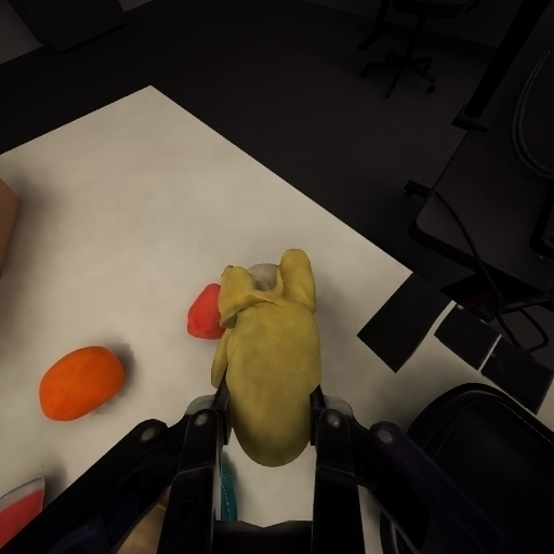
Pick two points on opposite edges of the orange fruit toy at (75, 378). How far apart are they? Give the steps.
Real size ≈ 5.3 cm
Opposite edges: (62, 358), (95, 408)
Size in pixels = √((95 - 62)² + (408 - 358)²) = 60 px
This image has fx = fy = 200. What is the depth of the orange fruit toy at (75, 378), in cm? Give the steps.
Distance from the camera = focal length · real size / size in pixels = 200 · 5.3 / 60 = 17.7 cm
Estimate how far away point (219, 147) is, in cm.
33.3
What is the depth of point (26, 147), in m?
0.347
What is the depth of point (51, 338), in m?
0.219
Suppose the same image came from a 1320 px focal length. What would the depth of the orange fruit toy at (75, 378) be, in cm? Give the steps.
Distance from the camera = focal length · real size / size in pixels = 1320 · 5.3 / 60 = 116.6 cm
